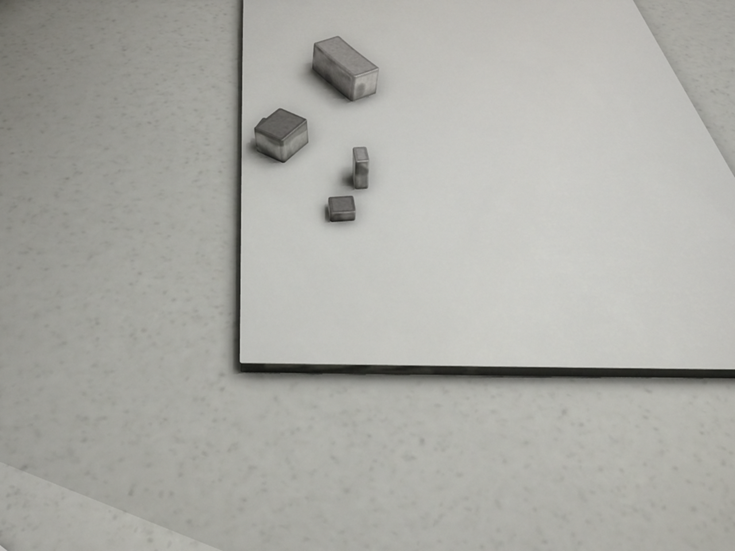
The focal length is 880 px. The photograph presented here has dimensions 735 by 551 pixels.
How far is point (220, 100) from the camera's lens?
0.570 meters

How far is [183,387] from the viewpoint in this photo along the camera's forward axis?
41.4 cm

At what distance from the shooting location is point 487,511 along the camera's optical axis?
0.382 m

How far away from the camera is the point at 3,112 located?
545mm

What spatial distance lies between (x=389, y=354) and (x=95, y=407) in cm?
13.9

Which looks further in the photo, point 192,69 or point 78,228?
point 192,69

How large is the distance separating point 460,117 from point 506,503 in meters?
0.267

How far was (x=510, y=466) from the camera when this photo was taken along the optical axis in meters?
0.398

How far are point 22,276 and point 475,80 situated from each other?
31.5 centimetres

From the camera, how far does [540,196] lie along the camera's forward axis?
51.6 cm

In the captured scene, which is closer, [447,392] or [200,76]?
[447,392]

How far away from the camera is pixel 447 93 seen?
1.902ft

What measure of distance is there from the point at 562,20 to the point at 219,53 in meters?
0.254

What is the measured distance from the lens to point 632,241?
0.494 metres

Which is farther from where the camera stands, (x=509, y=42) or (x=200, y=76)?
(x=509, y=42)

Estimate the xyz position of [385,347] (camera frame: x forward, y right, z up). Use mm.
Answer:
(429, 9, -35)

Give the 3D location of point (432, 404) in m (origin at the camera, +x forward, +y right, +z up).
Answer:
(0.418, 0.031, -0.062)
